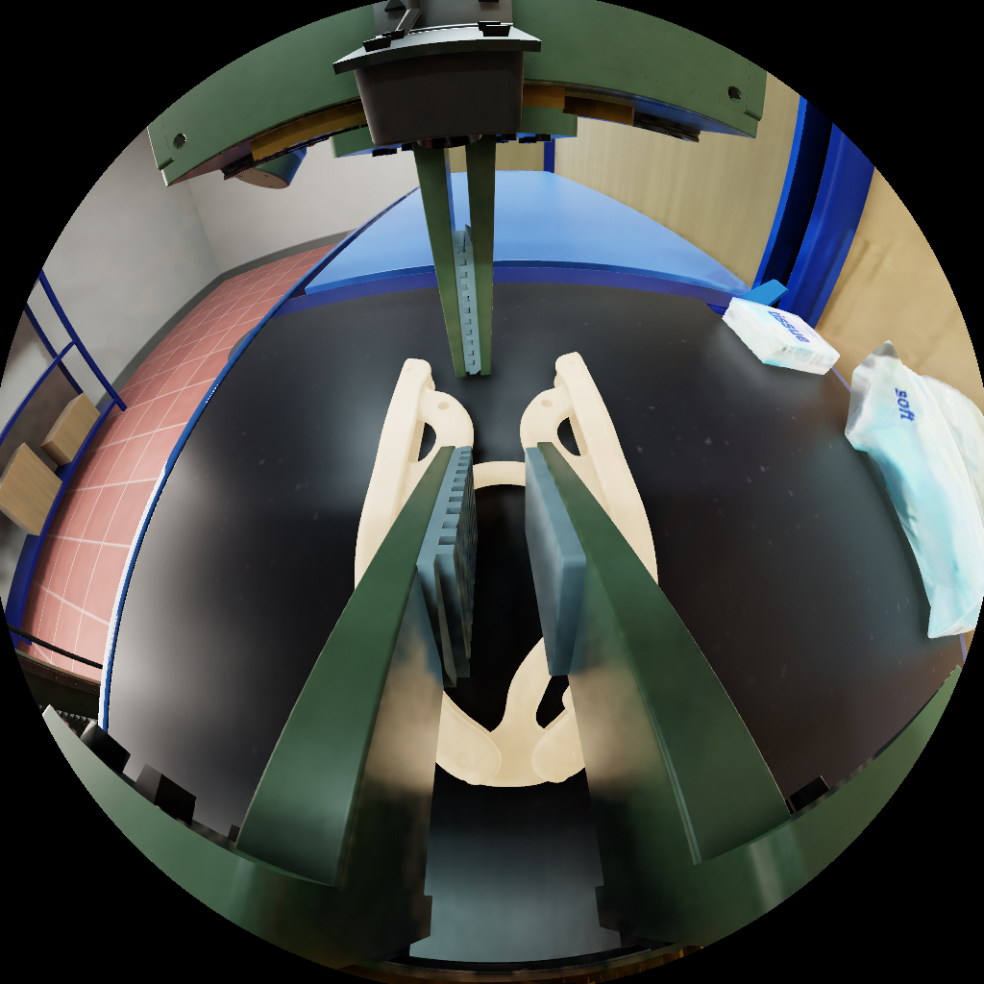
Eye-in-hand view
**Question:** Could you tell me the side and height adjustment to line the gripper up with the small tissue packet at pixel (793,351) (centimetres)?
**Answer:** right by 15.5 cm; up by 5.2 cm

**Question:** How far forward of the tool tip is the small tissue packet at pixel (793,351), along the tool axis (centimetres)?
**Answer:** approximately 6.2 cm

